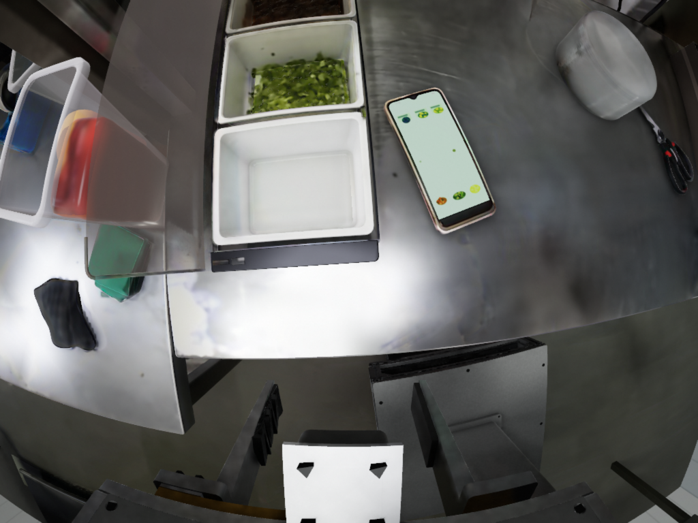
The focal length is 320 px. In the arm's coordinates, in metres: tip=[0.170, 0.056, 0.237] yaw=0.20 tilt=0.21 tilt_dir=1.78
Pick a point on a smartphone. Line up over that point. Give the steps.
Smartphone: pixel (457, 172)
Spot straight below the gripper: (348, 330)
Gap right in the picture ≈ 0.120 m
Gap up in the picture ≈ 0.174 m
Picture right, in the arm's axes = (cos(yaw), sin(yaw)) = (cos(0.20), sin(0.20)) = (0.980, 0.199)
Picture up, in the arm's axes = (-sin(yaw), cos(yaw)) = (-0.199, 0.980)
Move = gap right × picture right + gap up × picture up = 0.120 × (0.980, 0.199) + 0.174 × (-0.199, 0.980) = (0.083, 0.194) m
Target = tip + move = (0.170, 0.056) + (0.083, 0.194) = (0.253, 0.250) m
Distance to move = √(0.083² + 0.194²) = 0.211 m
Lined up to begin with (within 0.02 m)? 0.211 ≥ 0.02, so no
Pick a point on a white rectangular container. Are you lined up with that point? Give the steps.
White rectangular container: pixel (284, 180)
Spot straight below the gripper: (348, 330)
Gap right in the picture ≈ -0.067 m
Gap up in the picture ≈ 0.159 m
Picture right, in the arm's axes = (cos(yaw), sin(yaw)) = (cos(0.20), sin(0.20)) = (0.980, 0.199)
Picture up, in the arm's axes = (-sin(yaw), cos(yaw)) = (-0.199, 0.980)
Move = gap right × picture right + gap up × picture up = -0.067 × (0.980, 0.199) + 0.159 × (-0.199, 0.980) = (-0.097, 0.142) m
Target = tip + move = (0.170, 0.056) + (-0.097, 0.142) = (0.073, 0.198) m
Distance to move = √((-0.097)² + 0.142²) = 0.172 m
Lined up (within 0.02 m)? 0.172 ≥ 0.02, so no
